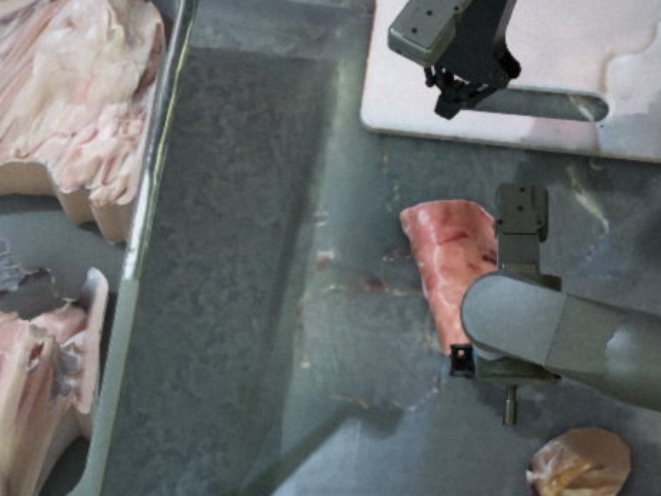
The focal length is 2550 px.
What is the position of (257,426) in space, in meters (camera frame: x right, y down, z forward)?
(-0.060, 0.147, 2.103)

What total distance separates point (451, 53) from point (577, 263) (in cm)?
21.8

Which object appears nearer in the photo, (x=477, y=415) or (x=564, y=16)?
(x=477, y=415)

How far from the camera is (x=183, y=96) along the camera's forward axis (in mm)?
2250

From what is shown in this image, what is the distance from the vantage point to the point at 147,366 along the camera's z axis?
2129 mm

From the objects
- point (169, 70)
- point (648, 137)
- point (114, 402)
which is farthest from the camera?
point (648, 137)

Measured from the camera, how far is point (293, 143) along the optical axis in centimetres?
222.7

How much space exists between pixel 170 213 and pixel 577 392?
38.2 centimetres

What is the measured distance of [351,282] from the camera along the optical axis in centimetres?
216.4

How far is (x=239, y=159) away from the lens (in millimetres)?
2220

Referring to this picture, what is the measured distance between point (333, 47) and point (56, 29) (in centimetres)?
27.1

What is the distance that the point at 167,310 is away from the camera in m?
2.152

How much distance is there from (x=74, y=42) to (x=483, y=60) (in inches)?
13.46

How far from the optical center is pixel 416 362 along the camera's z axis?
6.983ft

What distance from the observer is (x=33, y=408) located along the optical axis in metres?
2.026

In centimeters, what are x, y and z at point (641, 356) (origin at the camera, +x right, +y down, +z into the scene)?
(21.6, 7.5, 177.1)

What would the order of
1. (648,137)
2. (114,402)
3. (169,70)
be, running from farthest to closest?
(648,137)
(169,70)
(114,402)

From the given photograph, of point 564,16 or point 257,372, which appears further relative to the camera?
point 564,16

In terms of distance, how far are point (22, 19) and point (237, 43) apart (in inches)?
7.98

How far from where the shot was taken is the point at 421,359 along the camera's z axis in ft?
6.987

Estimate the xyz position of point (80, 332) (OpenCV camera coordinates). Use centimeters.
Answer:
(-20.6, 7.0, 210.4)

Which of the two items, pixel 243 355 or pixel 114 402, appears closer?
pixel 114 402

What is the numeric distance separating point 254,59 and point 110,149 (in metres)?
0.207
